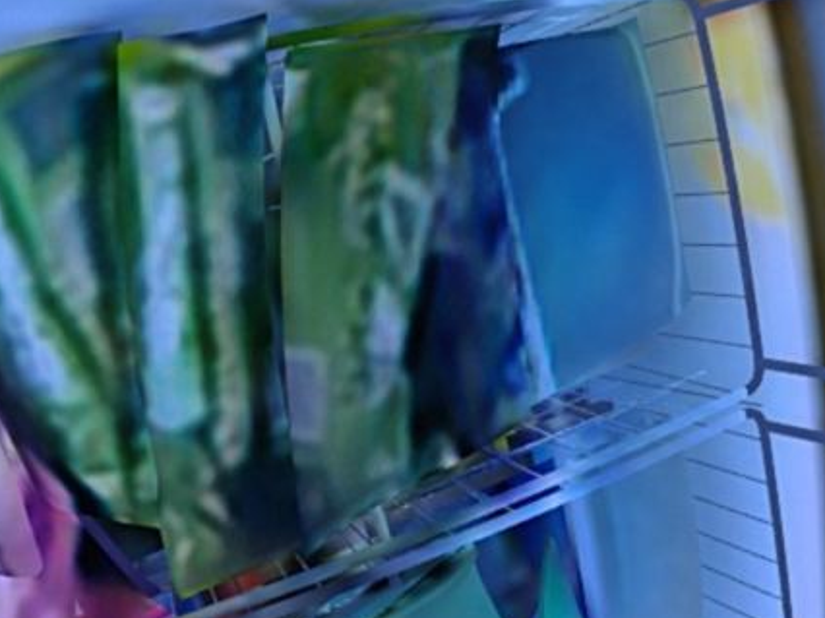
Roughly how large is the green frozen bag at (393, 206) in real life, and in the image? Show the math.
Actual size: about 15.7 cm
Edge pixels: (380, 36), (415, 483)
Apparent size = sqrt((415 - 380)^2 + (483 - 36)^2) = 448 px
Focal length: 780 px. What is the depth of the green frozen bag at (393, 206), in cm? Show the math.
Distance from the camera = focal length * actual size / apparent size = 780 * 15.7 / 448 = 27.3 cm
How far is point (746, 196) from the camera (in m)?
0.33
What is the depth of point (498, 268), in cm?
28.0
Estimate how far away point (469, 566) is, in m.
0.28
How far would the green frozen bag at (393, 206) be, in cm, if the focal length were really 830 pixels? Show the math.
Distance from the camera = focal length * actual size / apparent size = 830 * 15.7 / 448 = 29.1 cm
